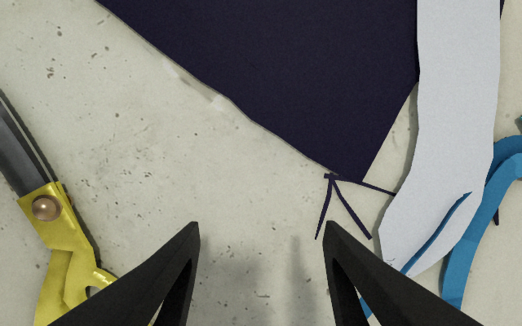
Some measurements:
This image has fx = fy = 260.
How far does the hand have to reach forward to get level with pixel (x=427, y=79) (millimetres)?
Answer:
about 75 millimetres
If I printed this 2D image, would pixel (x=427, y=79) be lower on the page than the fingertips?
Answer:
no
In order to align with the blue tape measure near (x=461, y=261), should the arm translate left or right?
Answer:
right
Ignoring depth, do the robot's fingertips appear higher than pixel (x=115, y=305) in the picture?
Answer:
yes
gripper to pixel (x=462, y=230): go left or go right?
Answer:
right
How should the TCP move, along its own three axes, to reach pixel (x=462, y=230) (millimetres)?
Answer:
right 125 millimetres, down 35 millimetres and forward 37 millimetres
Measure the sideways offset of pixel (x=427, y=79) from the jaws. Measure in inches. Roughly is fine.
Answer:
right 4 inches
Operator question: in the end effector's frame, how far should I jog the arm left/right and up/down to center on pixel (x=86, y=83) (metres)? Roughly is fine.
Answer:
left 0.11 metres and up 0.04 metres
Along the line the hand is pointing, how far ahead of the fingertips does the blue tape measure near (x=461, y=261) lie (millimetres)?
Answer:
about 32 millimetres
